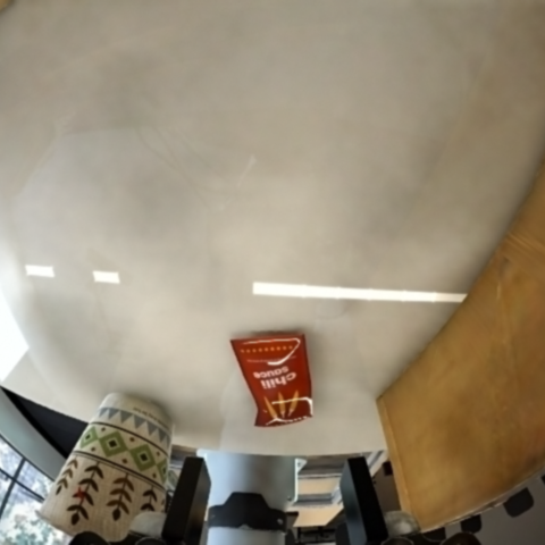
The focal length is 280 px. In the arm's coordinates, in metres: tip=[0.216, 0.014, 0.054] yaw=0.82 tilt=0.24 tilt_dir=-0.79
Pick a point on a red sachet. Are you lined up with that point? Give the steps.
Red sachet: pixel (274, 384)
Spot straight below the gripper: (275, 371)
Gap right in the image ≈ -0.001 m
Gap up in the image ≈ -0.011 m
Image right, in the arm's axes = (cos(yaw), sin(yaw)) = (cos(0.82), sin(0.82)) = (0.682, 0.731)
Image up, in the arm's axes = (-sin(yaw), cos(yaw)) = (-0.731, 0.682)
Move = gap right × image right + gap up × image up = -0.001 × (0.682, 0.731) + (-0.011) × (-0.731, 0.682) = (0.007, -0.008) m
New position = tip + move = (0.216, 0.014) + (0.007, -0.008) = (0.223, 0.006) m
Distance to move = √(0.007² + (-0.008)²) = 0.011 m
Lined up (within 0.02 m)? 0.011 < 0.02, so yes
